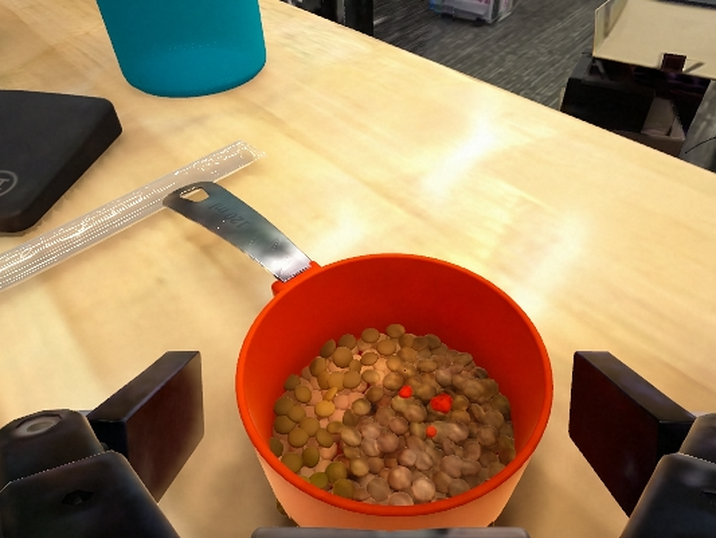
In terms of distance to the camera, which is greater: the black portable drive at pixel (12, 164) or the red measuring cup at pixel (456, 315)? black portable drive
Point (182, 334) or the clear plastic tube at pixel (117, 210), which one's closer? point (182, 334)
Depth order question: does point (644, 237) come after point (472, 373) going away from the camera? yes
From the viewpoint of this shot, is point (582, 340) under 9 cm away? no
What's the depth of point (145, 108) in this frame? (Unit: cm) 29.8
